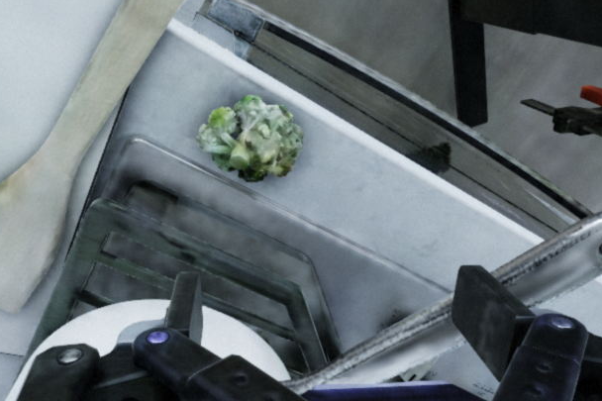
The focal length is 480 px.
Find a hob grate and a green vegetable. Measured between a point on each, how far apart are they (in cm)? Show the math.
Hob grate: pixel (135, 214), depth ≈ 30.6 cm
Green vegetable: pixel (260, 156), depth ≈ 29.9 cm
Gap in the image plane ≈ 8.7 cm
Depth gap = 30.6 − 29.9 = 0.7 cm
Straight-line distance = √(gap in the image plane² + depth gap²) = √(8.7² + 0.7²) = 8.7 cm
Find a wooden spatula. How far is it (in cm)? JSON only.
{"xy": [32, 232], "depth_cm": 33.3}
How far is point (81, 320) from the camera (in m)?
0.298
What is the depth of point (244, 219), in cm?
34.9
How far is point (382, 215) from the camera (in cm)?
36.5
